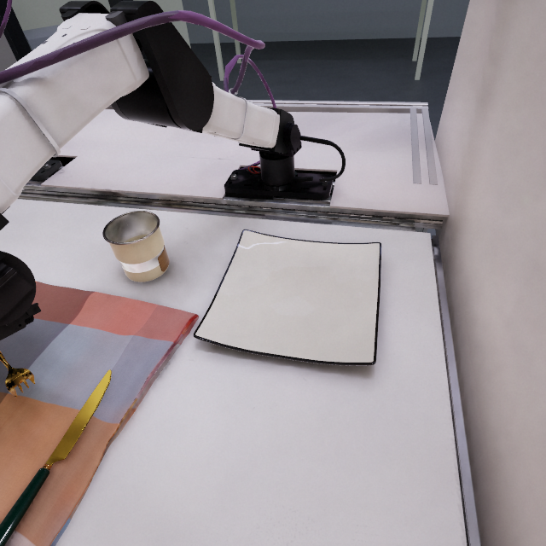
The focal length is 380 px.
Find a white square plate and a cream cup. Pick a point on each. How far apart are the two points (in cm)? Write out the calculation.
White square plate: pixel (265, 300), depth ≈ 51.3 cm
Cream cup: pixel (130, 239), depth ≈ 58.3 cm
Gap across the image ≈ 22.9 cm
Depth gap = 58.3 − 51.3 = 7.0 cm
Distance = √(gap across the image² + depth gap²) = √(22.9² + 7.0²) = 23.9 cm
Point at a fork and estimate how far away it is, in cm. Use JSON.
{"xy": [11, 383], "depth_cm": 38.2}
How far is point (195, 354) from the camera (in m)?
0.465
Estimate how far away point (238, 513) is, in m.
0.337
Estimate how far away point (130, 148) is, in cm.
90.7
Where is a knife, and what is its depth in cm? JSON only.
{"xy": [69, 440], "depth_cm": 38.9}
